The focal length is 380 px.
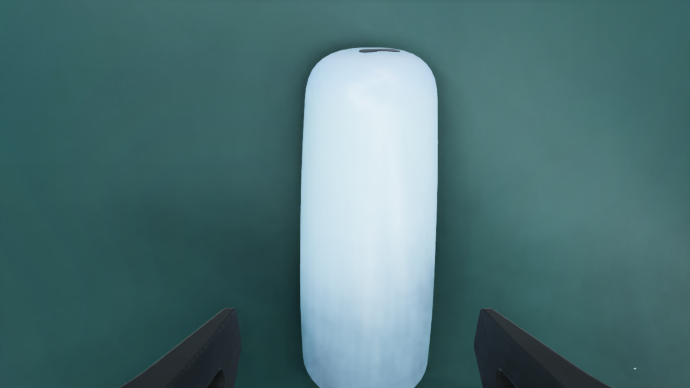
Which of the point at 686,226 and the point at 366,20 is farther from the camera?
the point at 686,226

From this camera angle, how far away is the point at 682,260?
0.149m

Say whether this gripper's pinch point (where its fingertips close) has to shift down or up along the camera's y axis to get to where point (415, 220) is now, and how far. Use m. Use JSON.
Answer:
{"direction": "up", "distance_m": 0.030}

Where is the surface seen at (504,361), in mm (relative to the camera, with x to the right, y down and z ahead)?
(36, 37, 85)

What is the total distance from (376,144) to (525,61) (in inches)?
2.38

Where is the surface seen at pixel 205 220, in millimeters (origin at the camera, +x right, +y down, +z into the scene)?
(-44, 8, 121)

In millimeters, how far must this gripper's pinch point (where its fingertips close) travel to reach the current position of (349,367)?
11

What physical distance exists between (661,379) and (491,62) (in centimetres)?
18.1

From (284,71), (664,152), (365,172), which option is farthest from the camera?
(664,152)

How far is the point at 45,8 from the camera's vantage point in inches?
3.63

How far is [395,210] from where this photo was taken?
0.086 meters

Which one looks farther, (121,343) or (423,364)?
(121,343)

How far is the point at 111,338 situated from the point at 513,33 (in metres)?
0.166

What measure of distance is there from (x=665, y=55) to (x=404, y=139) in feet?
0.303

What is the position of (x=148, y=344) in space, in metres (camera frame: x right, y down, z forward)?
(-0.072, 0.056, 0.141)

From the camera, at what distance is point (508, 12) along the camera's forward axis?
0.103 metres

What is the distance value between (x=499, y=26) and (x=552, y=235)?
7.6 centimetres

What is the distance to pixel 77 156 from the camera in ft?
0.356

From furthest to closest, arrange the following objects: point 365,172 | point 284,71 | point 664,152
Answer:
point 664,152, point 284,71, point 365,172

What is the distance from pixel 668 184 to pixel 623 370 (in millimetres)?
96

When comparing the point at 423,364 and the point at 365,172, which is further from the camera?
the point at 423,364

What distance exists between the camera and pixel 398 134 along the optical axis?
8.0cm

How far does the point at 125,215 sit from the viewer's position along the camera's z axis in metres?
0.118

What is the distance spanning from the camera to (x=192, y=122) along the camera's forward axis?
107mm

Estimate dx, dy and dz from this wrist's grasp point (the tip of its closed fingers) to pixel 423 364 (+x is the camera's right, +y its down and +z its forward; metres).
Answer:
(0.020, 0.014, 0.009)

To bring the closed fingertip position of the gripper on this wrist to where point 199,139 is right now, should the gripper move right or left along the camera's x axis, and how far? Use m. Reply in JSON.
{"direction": "left", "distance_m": 0.045}

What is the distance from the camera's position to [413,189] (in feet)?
0.282
